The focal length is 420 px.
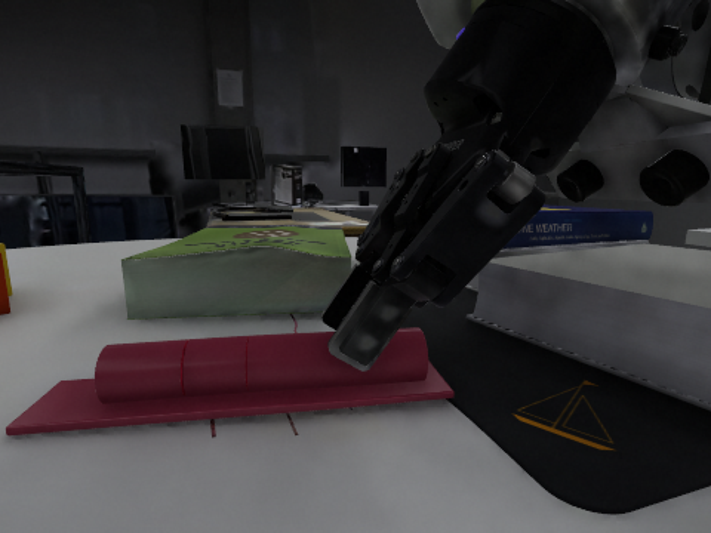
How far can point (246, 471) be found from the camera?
0.514 ft

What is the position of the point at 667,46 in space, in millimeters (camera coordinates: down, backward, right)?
(-90, -173, 128)

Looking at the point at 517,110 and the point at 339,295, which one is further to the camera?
the point at 339,295

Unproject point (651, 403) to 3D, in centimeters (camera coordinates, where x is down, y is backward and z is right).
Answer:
(6.5, -20.1, 14.1)

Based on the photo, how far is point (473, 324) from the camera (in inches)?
12.35

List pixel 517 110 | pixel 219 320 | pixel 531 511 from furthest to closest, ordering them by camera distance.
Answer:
pixel 219 320, pixel 517 110, pixel 531 511

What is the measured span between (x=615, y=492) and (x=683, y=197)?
0.126 m

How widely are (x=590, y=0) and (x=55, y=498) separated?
0.267 m

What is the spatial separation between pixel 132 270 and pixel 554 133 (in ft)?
0.977

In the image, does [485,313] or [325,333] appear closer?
[325,333]

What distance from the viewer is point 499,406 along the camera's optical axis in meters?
0.198

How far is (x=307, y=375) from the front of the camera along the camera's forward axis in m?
0.199

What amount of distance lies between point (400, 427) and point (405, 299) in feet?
0.185

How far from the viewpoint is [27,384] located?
0.225 metres

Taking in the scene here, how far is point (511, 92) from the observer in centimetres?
16.9

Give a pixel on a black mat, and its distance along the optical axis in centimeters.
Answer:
(517, 388), 21.5 centimeters

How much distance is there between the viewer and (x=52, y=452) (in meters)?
0.168

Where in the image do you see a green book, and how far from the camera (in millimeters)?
[240, 270], 329 millimeters

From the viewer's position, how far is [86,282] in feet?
1.507
